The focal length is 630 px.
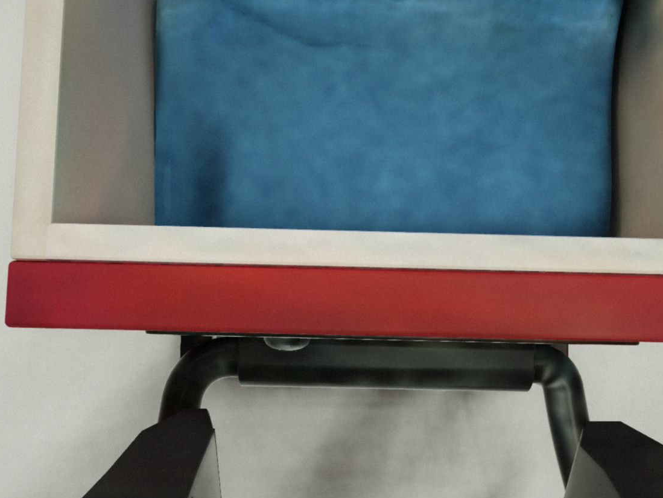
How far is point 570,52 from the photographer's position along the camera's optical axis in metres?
0.138

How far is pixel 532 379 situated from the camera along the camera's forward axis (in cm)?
12.4

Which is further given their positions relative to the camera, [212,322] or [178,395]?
[178,395]

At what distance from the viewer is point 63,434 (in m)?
0.173

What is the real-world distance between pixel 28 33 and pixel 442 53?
0.288ft

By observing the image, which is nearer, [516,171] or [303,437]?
[516,171]

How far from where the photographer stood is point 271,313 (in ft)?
0.286

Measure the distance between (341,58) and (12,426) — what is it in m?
0.132

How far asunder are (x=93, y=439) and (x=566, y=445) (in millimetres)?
123

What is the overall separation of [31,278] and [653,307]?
0.087 m

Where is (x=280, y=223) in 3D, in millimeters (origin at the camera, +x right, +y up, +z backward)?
(-11, 5, -136)

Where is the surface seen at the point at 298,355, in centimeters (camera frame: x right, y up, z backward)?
(-0.6, -2.1, -12.4)

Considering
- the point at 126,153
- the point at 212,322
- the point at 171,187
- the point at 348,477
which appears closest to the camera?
the point at 212,322

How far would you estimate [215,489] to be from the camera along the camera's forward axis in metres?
0.088

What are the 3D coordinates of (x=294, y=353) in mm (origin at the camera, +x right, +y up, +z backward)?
(-7, -21, -124)

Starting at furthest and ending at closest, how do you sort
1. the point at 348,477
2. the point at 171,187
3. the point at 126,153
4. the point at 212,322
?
the point at 348,477
the point at 171,187
the point at 126,153
the point at 212,322

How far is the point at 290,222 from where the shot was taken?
13.6 cm

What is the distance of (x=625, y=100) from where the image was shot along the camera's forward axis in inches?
5.31

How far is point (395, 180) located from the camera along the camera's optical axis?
5.20 inches

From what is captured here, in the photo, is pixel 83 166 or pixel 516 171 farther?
pixel 516 171

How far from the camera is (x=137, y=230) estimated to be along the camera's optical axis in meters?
0.088

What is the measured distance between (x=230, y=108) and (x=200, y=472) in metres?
0.082
